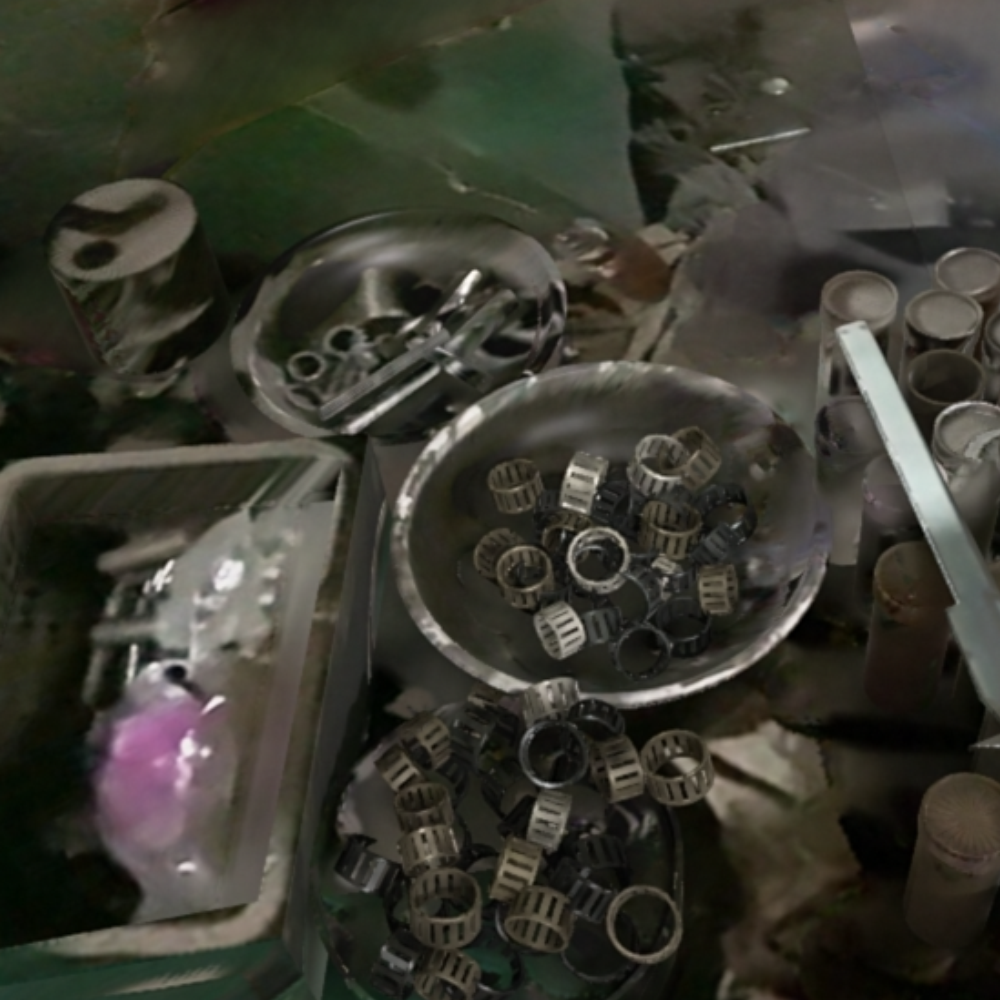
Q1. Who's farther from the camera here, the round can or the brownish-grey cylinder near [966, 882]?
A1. The round can.

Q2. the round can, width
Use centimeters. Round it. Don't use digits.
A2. Ten centimetres.

